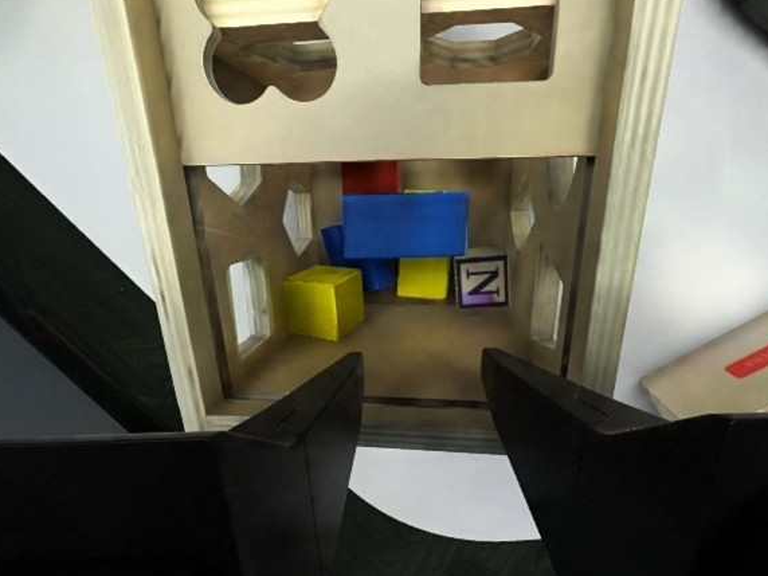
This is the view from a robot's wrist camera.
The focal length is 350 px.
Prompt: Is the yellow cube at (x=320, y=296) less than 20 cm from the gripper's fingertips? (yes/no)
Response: yes

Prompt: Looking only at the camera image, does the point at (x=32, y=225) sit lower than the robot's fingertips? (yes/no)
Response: No.

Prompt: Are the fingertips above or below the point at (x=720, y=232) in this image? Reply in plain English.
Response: In the image, the fingertips are below the point at (x=720, y=232).

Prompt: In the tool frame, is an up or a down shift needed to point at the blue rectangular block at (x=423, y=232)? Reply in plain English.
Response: In the end effector's frame, pointing straight at the blue rectangular block at (x=423, y=232) requires the gripper to move up.

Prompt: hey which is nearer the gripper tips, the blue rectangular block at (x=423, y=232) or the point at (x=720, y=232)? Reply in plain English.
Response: Relative to the fingertips, the closer of the blue rectangular block at (x=423, y=232) and the point at (x=720, y=232) is the blue rectangular block at (x=423, y=232).

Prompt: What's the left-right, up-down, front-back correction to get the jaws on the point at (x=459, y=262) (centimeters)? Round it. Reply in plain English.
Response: Seen from the gripper's frame, the fingertips reach the point at (x=459, y=262) by moving 3 cm to the right, 1 cm up and 9 cm forward.

